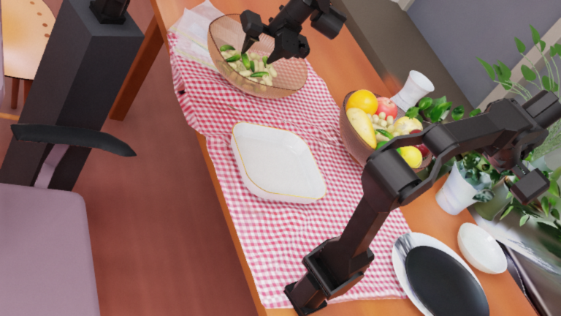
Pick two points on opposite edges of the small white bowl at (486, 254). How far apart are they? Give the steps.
Physical size: about 14.2 cm
Opposite edges: (459, 228), (502, 272)
Size in pixels = sqrt((502 - 459)^2 + (272 - 228)^2) = 62 px
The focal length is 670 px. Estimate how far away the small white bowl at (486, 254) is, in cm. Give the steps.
Depth = focal length * physical size / size in pixels = 670 * 14.2 / 62 = 153.5 cm
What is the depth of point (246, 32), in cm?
150.7
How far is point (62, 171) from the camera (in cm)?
178.5
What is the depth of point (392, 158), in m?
0.95
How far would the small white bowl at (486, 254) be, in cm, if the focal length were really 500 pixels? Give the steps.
Depth = focal length * physical size / size in pixels = 500 * 14.2 / 62 = 114.5 cm
